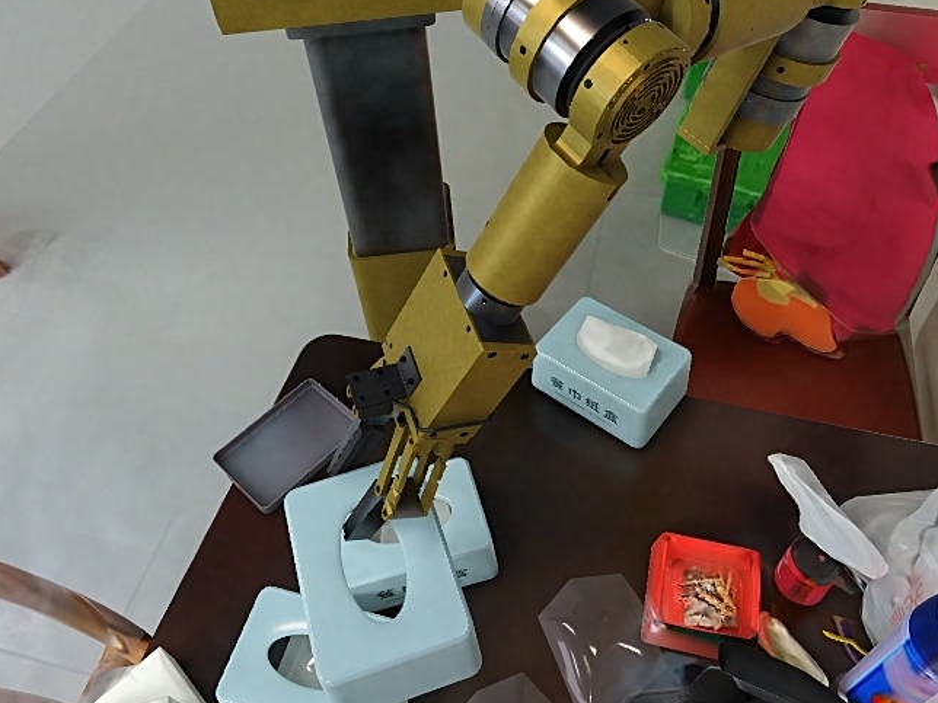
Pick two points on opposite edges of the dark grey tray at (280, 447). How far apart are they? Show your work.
Physical size ≈ 15.6 cm
Opposite edges: (238, 487), (337, 400)
Apparent size = √((337 - 238)² + (487 - 400)²) = 132 px
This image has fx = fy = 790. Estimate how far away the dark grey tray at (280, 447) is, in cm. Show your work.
Distance from the camera = focal length × physical size / apparent size = 790 × 15.6 / 132 = 93.4 cm
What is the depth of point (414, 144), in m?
1.017
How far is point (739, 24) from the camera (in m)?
0.435
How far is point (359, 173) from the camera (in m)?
1.047
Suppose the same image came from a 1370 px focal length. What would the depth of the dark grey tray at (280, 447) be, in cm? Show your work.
Distance from the camera = focal length × physical size / apparent size = 1370 × 15.6 / 132 = 161.9 cm
